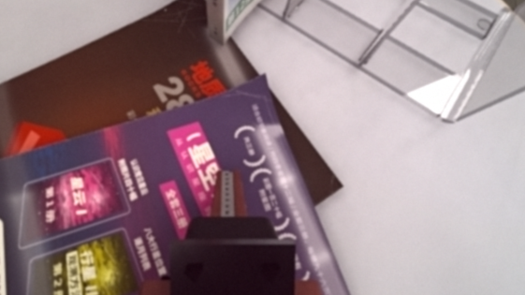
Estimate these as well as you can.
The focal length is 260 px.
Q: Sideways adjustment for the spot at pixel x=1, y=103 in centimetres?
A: The side-to-side move that centers the gripper on the spot at pixel x=1, y=103 is 17.6 centimeters left.
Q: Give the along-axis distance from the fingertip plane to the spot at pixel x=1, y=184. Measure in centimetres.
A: The gripper's remaining advance to be level with the spot at pixel x=1, y=184 is 1.5 centimeters.
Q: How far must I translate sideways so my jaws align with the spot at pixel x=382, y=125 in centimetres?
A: Laterally, the spot at pixel x=382, y=125 lies away from the gripper tips by 12.3 centimeters right.
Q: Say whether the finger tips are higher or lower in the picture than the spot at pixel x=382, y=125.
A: The finger tips are lower in the picture.
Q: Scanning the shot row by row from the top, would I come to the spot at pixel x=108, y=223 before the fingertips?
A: No.
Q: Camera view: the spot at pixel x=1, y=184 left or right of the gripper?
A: The lateral correction needed for the spot at pixel x=1, y=184 is to the left.
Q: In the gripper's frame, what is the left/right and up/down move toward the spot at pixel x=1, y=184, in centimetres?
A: Aligning the claw with the spot at pixel x=1, y=184 in the gripper's own frame takes 15.3 centimeters left and 1.4 centimeters down.
